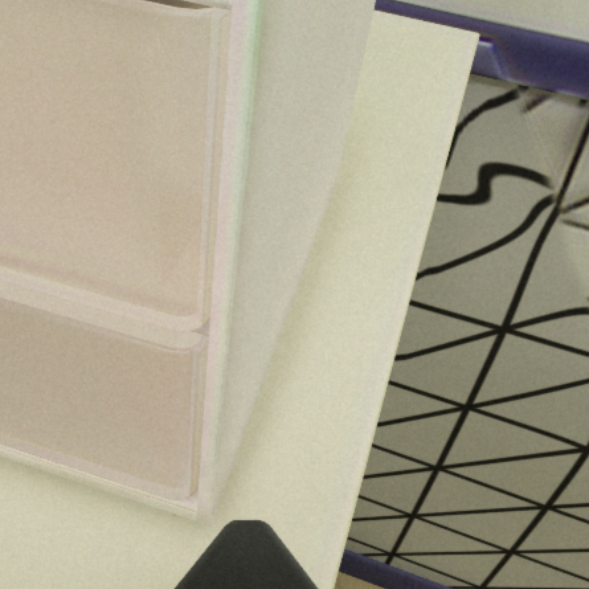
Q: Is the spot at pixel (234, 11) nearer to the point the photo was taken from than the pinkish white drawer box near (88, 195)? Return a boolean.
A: True
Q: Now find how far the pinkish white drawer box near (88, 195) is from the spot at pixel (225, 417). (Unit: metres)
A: 0.059 m
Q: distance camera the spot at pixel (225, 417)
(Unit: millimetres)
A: I'd say 141 mm.
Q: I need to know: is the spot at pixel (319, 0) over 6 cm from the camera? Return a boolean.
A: True
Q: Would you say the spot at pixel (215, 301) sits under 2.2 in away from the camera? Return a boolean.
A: False
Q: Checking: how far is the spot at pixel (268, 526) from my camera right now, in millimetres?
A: Around 69 mm.
